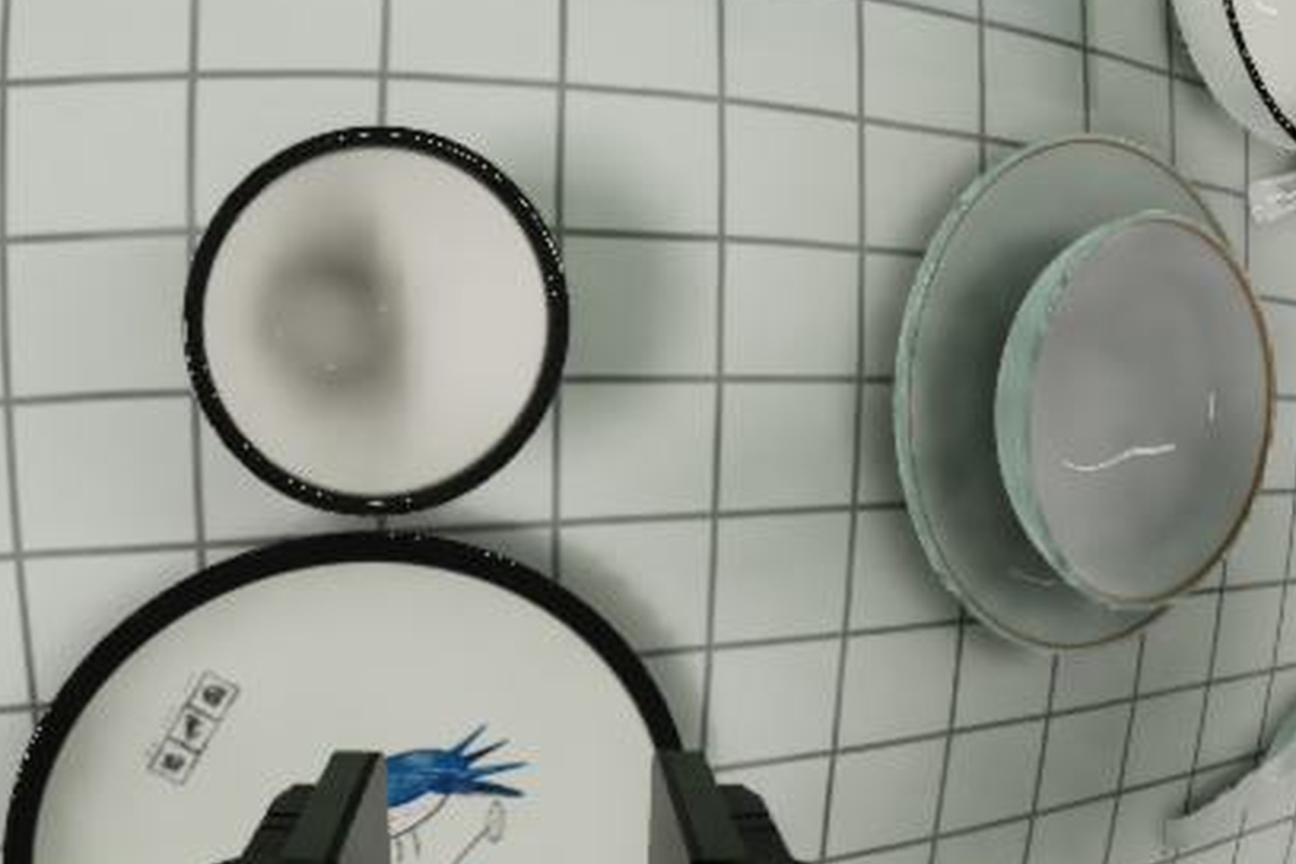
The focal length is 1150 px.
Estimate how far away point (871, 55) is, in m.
0.31
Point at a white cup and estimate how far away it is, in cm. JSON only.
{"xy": [408, 366], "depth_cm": 27.1}
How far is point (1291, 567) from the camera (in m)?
0.42
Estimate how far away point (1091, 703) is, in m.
0.39
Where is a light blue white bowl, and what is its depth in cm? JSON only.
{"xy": [1116, 468], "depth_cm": 35.5}
